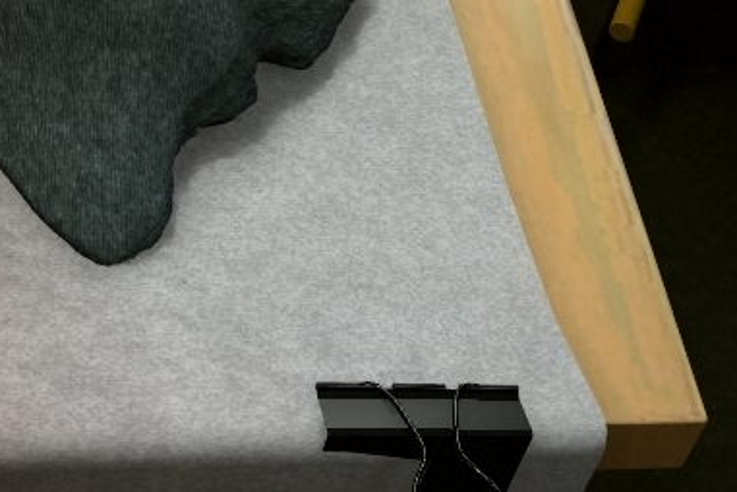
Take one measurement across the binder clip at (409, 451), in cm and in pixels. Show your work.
Actual size ≈ 6.9 cm
Endpoints: (323, 450), (524, 454)
Apparent size = √((524 - 323)² + (454 - 450)²) = 201 px
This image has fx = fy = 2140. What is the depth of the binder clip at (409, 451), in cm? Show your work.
Distance from the camera = focal length · actual size / apparent size = 2140 · 6.9 / 201 = 73.5 cm
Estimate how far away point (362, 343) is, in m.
0.71
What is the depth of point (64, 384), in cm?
66.5
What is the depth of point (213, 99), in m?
0.74
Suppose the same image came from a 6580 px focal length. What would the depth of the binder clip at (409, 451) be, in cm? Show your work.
Distance from the camera = focal length · actual size / apparent size = 6580 · 6.9 / 201 = 225.9 cm
